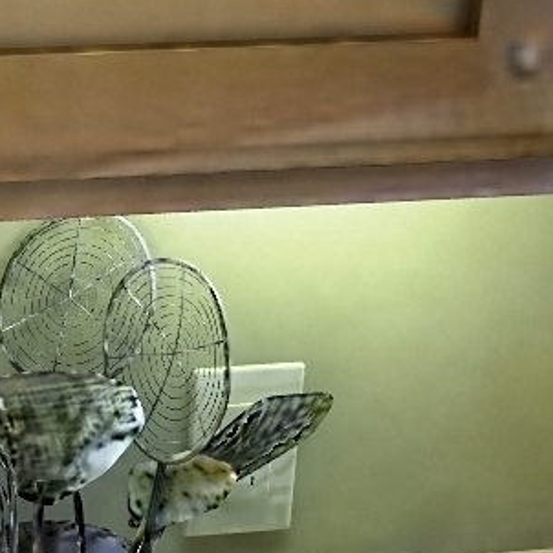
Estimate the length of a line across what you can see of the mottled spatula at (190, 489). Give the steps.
True size ≈ 3.0 cm
Opposite edges: (181, 463), (199, 514)
Apparent size = √((199 - 181)² + (514 - 463)²) = 54 px
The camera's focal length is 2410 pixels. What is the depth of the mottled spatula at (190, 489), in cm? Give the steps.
Distance = focal length × true size / apparent size = 2410 × 3.0 / 54 = 133.9 cm
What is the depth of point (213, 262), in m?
1.41
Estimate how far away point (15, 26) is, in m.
0.98
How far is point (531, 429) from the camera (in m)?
1.50
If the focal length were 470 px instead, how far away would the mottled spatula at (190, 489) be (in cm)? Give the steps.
Distance = focal length × true size / apparent size = 470 × 3.0 / 54 = 26.1 cm
